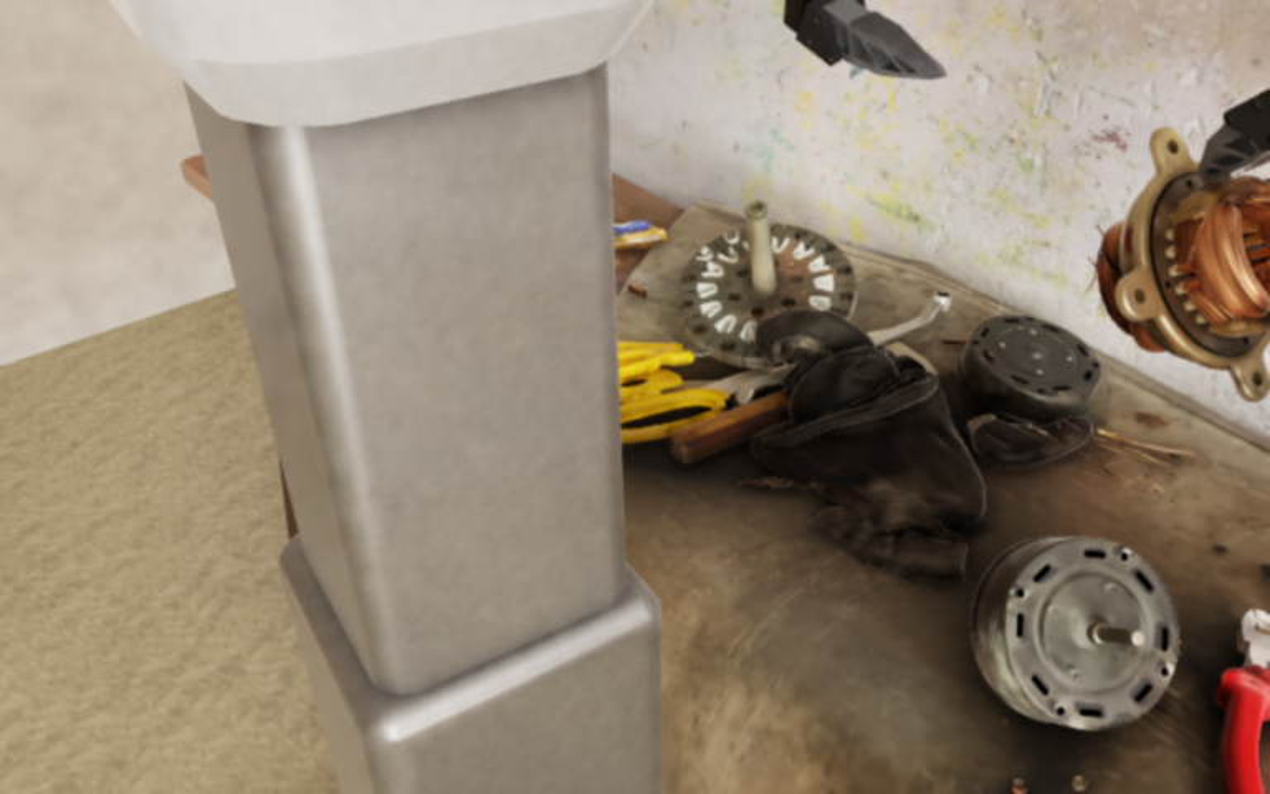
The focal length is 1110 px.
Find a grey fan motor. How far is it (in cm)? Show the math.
Location: (1095, 593)
Edge pixels: (971, 633), (1179, 633)
Size in pixels = 1179 − 971 = 208 px
Real size ≈ 9.8 cm
Depth = focal length × real size ÷ size in pixels = 1110 × 9.8 ÷ 208 = 52.3 cm
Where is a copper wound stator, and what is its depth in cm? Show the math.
Location: (1207, 313)
Edge pixels: (1159, 352), (1252, 175)
Size in pixels = √((1252 − 1159)² + (352 − 175)²) = 200 px
Real size ≈ 9.2 cm
Depth = focal length × real size ÷ size in pixels = 1110 × 9.2 ÷ 200 = 51.1 cm
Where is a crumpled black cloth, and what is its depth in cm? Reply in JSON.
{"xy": [834, 424], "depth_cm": 71.5}
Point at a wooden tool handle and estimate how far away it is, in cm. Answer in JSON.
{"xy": [749, 417], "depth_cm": 74.3}
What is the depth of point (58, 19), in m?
1.579
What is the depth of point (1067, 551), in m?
0.537
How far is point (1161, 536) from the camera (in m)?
0.664
